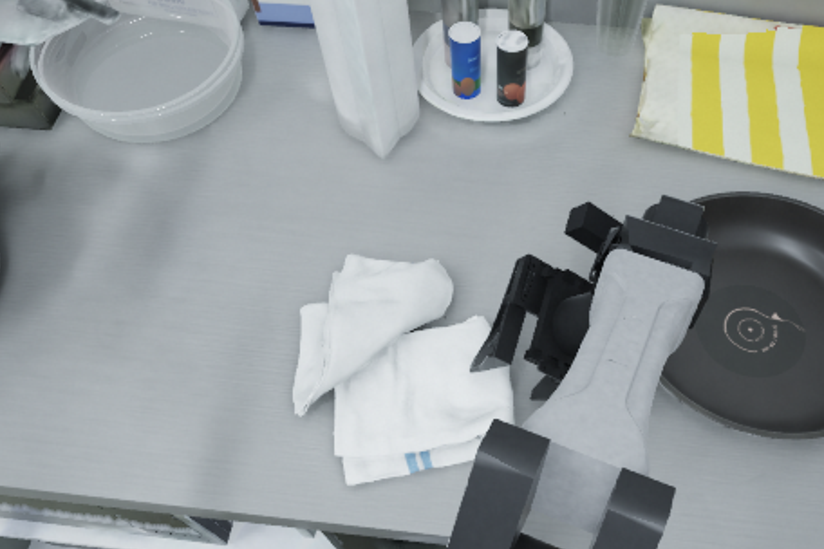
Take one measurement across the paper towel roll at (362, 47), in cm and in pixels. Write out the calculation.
Real size: about 10.7 cm
Opposite edges: (322, 53), (411, 42)
Apparent size = sqrt((411 - 322)^2 + (53 - 42)^2) = 90 px
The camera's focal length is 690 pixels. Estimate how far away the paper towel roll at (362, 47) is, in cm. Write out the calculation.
Depth = focal length * real size / apparent size = 690 * 10.7 / 90 = 82.0 cm
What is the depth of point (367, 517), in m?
0.691
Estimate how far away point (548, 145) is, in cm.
92.1
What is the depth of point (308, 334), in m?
0.755
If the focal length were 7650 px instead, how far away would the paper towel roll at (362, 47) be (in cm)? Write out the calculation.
Depth = focal length * real size / apparent size = 7650 * 10.7 / 90 = 909.5 cm
